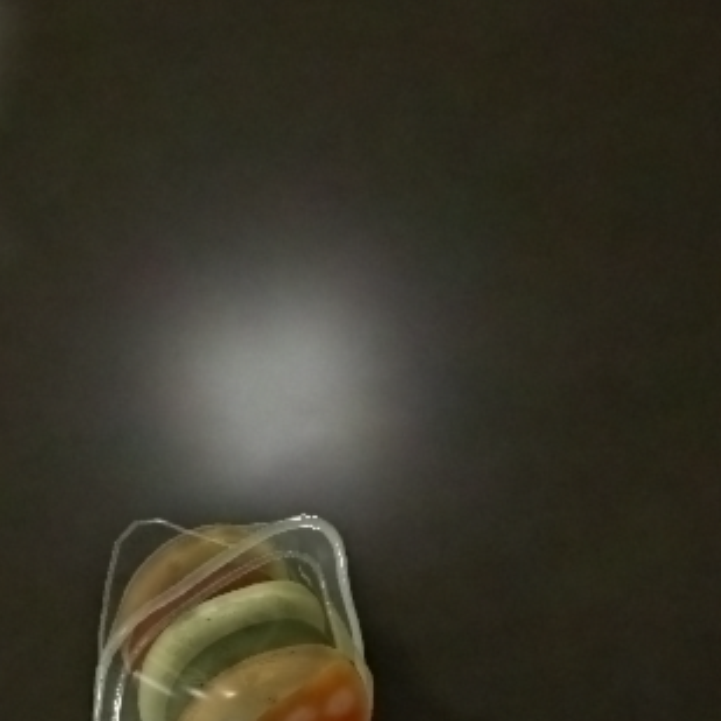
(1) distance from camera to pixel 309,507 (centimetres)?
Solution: About 16.0 centimetres.
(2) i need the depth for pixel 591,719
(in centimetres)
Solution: About 17.0 centimetres.
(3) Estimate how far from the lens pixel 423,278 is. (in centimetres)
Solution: About 15.3 centimetres.
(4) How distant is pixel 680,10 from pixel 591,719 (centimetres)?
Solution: About 9.2 centimetres.
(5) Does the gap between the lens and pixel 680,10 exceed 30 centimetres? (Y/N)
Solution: N.
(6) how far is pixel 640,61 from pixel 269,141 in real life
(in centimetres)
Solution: About 4.3 centimetres.
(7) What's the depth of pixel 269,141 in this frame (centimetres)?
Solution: About 14.7 centimetres.
